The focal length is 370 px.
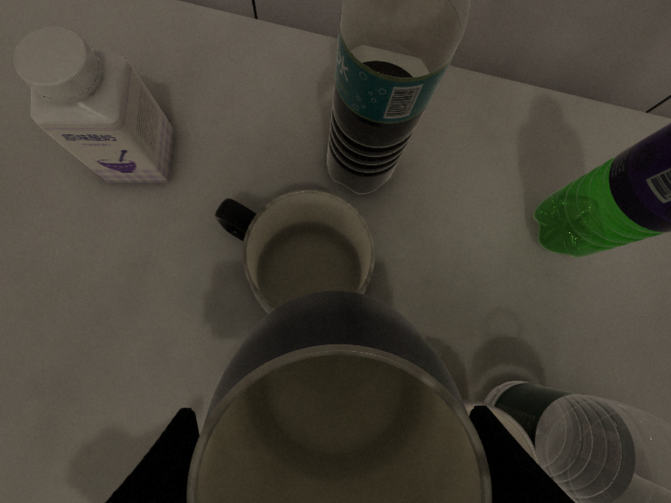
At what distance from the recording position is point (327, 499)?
0.160 metres

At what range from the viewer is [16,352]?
289 millimetres

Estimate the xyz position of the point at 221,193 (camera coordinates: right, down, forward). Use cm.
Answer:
(-10.2, -5.2, 33.0)

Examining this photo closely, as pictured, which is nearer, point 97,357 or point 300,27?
point 97,357

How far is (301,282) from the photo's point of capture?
31.2cm

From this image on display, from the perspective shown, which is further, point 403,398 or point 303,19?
point 303,19

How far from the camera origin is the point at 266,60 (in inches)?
14.31

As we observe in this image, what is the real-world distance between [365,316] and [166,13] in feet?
1.316

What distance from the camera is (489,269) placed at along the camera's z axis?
33.2cm

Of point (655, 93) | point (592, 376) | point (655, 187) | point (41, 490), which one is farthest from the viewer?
point (655, 93)

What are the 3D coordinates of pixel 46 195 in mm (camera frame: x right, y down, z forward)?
(-252, -49, 318)

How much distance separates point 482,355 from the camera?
31.5 cm

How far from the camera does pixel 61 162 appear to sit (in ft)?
1.068

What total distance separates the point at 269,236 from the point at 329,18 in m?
0.224

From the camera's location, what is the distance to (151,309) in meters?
0.303

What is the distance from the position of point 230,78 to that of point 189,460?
33.8cm

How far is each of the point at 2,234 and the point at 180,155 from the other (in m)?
0.161
